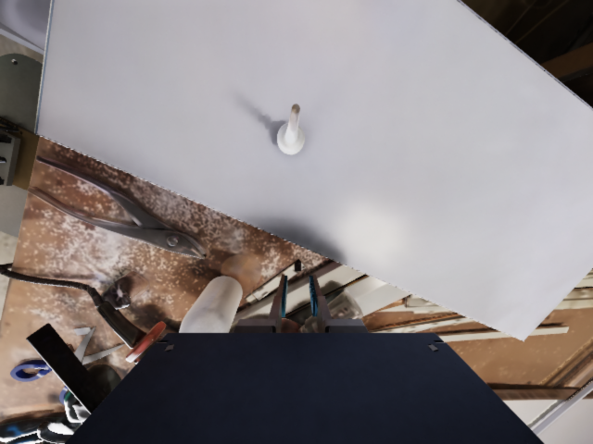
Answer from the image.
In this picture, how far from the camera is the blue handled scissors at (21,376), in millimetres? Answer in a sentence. The blue handled scissors at (21,376) lies at roughly 263mm from the camera.
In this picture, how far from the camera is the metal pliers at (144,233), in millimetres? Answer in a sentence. The metal pliers at (144,233) lies at roughly 219mm from the camera.
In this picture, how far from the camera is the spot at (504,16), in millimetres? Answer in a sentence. The spot at (504,16) lies at roughly 865mm from the camera.
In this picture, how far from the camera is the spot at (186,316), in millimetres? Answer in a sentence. The spot at (186,316) lies at roughly 185mm from the camera.
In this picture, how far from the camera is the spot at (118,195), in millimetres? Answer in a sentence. The spot at (118,195) lies at roughly 205mm from the camera.
